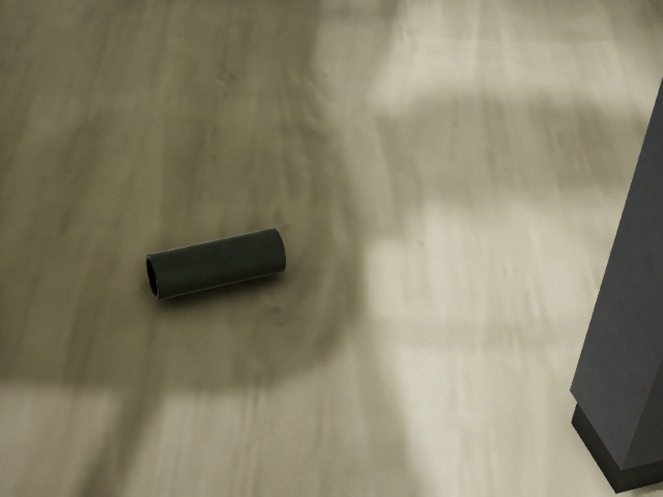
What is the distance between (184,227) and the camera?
1.829ft

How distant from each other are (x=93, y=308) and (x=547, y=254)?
0.711ft

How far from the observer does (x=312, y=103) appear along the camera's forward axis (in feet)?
2.117

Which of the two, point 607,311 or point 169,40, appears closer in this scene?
point 607,311

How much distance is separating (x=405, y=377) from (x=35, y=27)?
34.2 cm

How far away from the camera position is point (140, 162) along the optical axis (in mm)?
595

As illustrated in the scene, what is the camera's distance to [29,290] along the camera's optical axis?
0.518m

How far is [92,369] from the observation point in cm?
48.4

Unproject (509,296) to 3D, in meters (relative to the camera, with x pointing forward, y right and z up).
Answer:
(0.534, 0.082, -0.022)

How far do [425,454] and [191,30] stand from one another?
1.118 ft

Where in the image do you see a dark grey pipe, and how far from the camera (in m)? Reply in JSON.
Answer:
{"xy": [165, 268], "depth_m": 0.505}

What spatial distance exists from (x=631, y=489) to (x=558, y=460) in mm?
30

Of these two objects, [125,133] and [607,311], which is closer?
[607,311]

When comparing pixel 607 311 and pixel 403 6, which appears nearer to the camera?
pixel 607 311

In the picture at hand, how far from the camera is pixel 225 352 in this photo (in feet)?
1.628

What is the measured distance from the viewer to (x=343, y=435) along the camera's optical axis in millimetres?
466

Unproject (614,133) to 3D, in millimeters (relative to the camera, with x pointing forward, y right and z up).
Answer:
(641, 158, 64)

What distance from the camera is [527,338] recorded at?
51.4 cm
